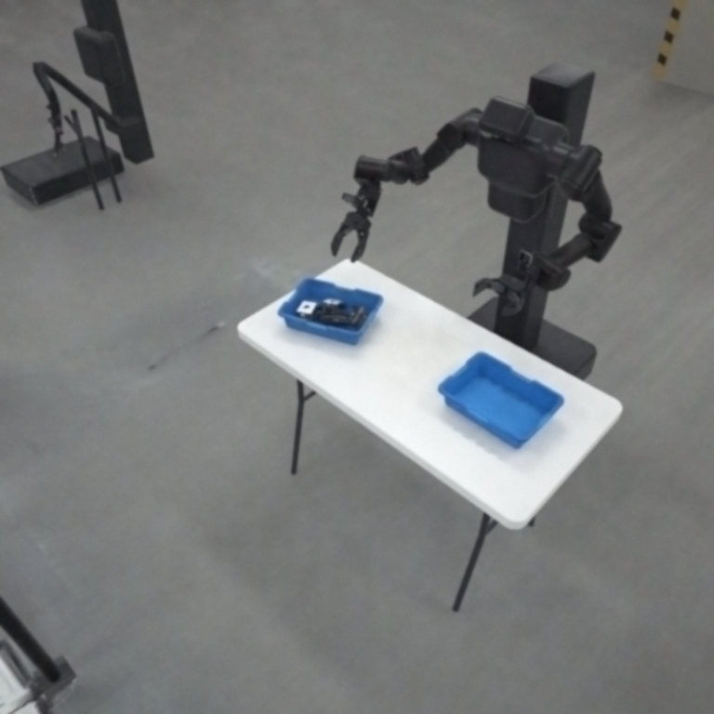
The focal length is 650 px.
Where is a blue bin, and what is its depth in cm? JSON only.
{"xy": [516, 406], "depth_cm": 200.9}
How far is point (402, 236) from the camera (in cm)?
412.6
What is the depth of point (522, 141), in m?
1.96
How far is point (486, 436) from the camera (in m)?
1.93
